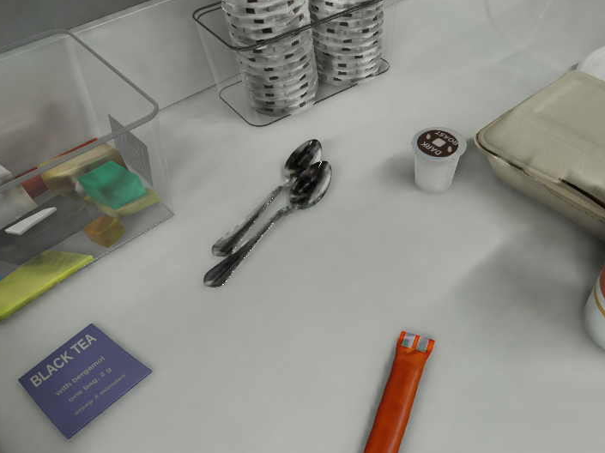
Question: What's the range from the camera to the metal spoons near x=311, y=187?
Answer: ~452 millimetres

Question: For my depth test, please say which of the blue sachet near x=93, y=372 and the coffee pod is the farther object.
Answer: The coffee pod

Question: Would you say the coffee pod is wider than 60 millimetres?
Answer: No

Question: The yellow packet near x=11, y=310 — depth?
Answer: ~375 millimetres

Question: Calculate the distance from the coffee pod near x=448, y=147 to the yellow packet near x=11, y=310.
Answer: ~400 millimetres

